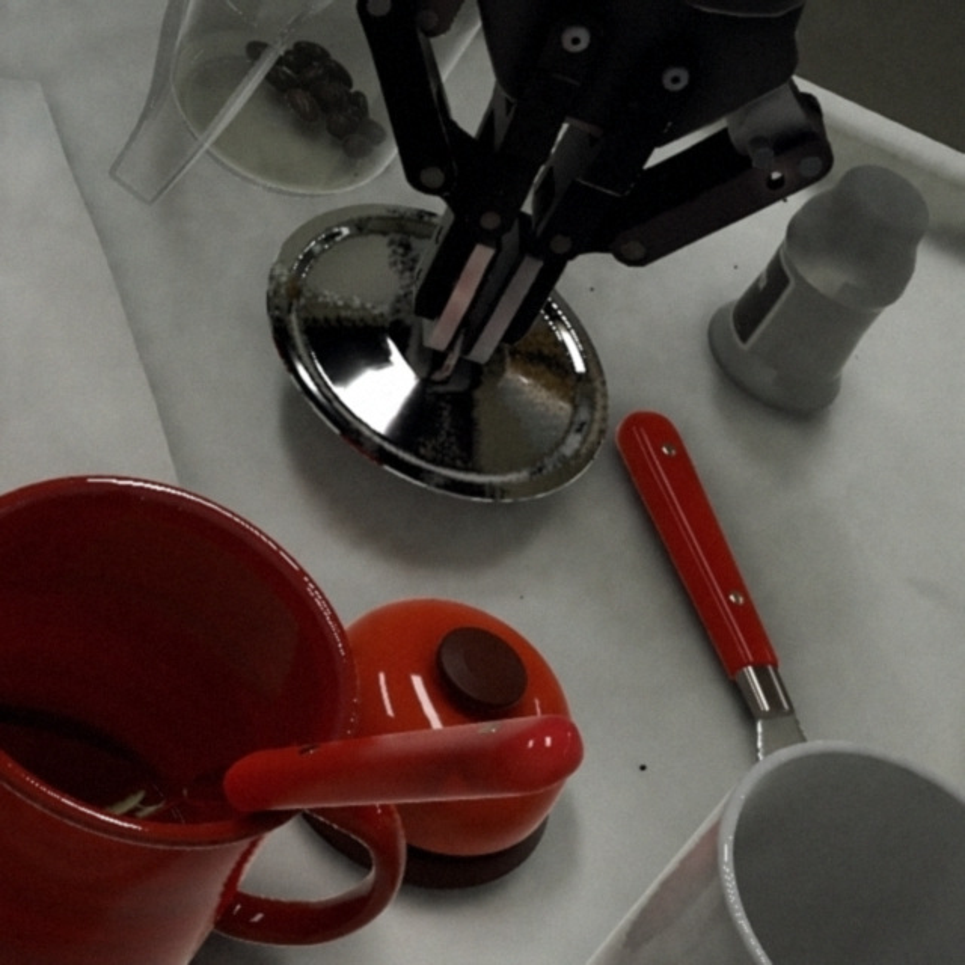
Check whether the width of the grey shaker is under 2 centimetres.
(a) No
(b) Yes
(a)
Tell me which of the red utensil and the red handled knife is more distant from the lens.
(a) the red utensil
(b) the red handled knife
(b)
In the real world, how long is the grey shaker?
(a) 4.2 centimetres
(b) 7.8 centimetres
(b)
